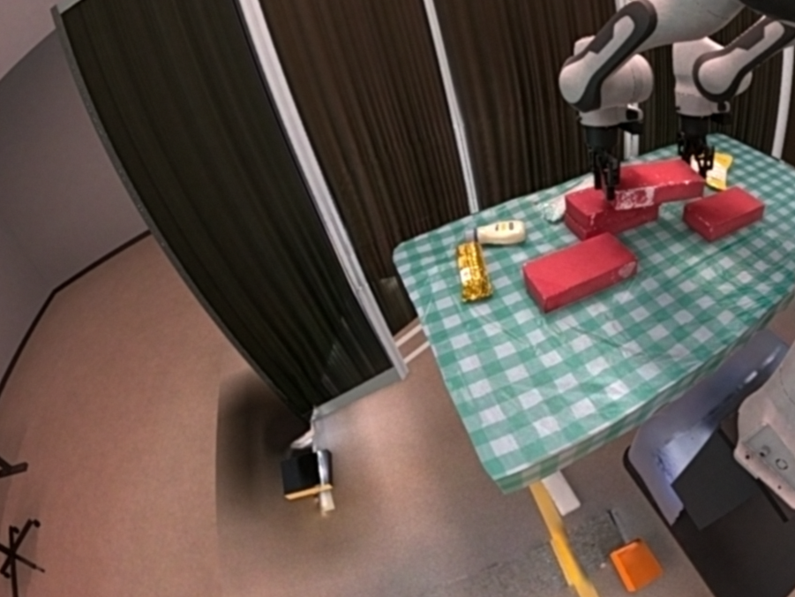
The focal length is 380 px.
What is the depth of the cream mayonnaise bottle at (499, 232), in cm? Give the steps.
True span ~ 12.0 cm
Edge pixels: (477, 232), (525, 232)
Span in pixels = 525 - 477 = 48 px
Depth = focal length * true span / span in pixels = 380 * 12.0 / 48 = 95.0 cm
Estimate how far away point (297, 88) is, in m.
0.91
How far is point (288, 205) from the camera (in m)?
1.04
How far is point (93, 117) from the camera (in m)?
0.64
